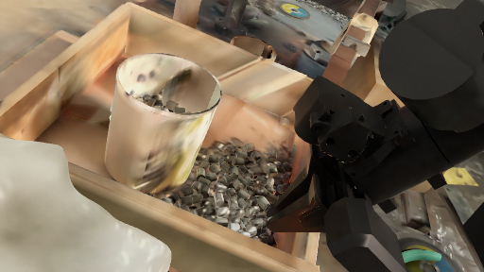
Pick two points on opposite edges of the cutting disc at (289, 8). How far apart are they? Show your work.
True size ≈ 7.0 cm
Edge pixels: (278, 5), (310, 16)
Size in the image = √((310 - 278)² + (16 - 5)²) = 34 px
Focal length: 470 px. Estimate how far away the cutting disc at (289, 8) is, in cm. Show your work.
Depth = focal length × true size / size in the image = 470 × 7.0 / 34 = 96.8 cm
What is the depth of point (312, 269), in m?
0.371
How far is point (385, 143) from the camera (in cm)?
32.7
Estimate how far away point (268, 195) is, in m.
0.501
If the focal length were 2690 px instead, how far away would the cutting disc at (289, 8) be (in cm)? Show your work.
Depth = focal length × true size / size in the image = 2690 × 7.0 / 34 = 553.8 cm
